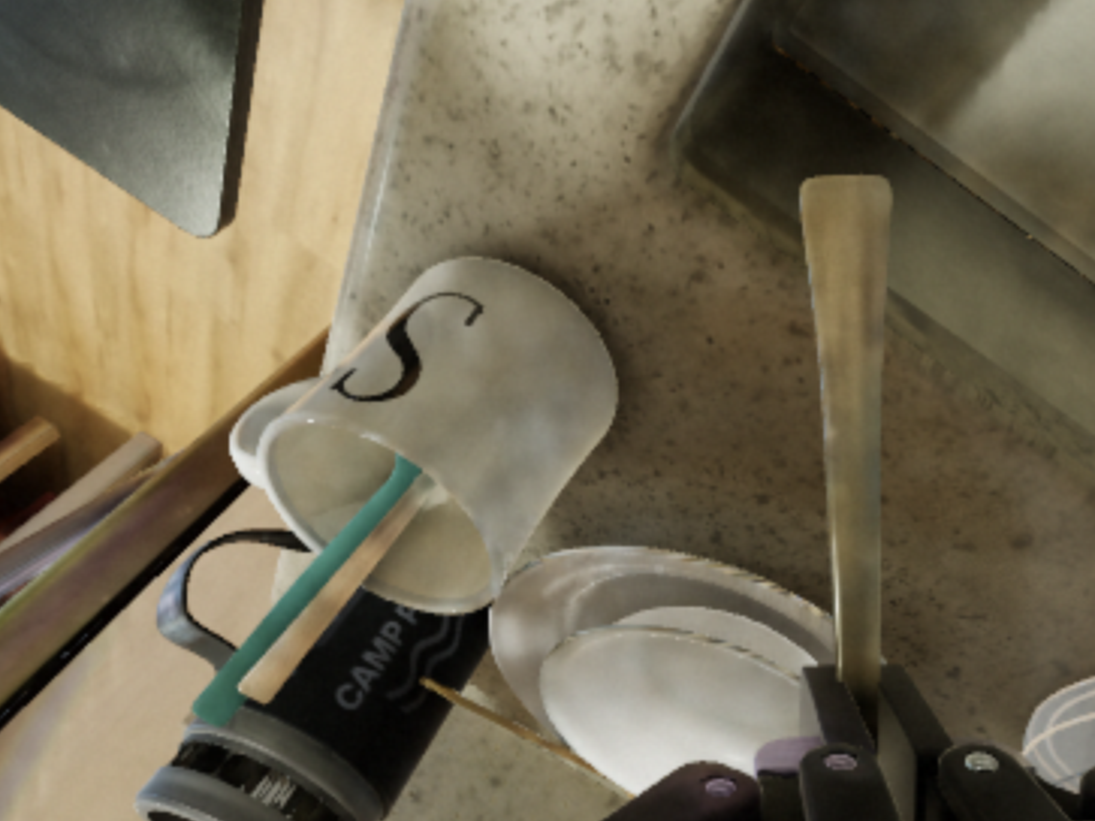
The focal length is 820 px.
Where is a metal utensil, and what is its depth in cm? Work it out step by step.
Position in the image: (852, 348)
Edge pixels: (846, 175), (846, 685)
Apparent span = 685 - 175 = 510 px
Real span ≈ 9.7 cm
Distance = focal length · real span / apparent span = 820 · 9.7 / 510 = 15.6 cm
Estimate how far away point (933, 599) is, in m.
0.360
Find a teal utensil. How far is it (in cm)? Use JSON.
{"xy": [215, 698], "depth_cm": 29.5}
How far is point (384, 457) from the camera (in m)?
0.335
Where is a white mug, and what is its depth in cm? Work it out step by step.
Position in the image: (499, 412)
Edge pixels: (361, 344), (539, 523)
Apparent span = √((539 - 361)² + (523 - 344)²) = 252 px
Real span ≈ 8.7 cm
Distance = focal length · real span / apparent span = 820 · 8.7 / 252 = 28.3 cm
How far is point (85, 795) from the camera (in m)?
0.490
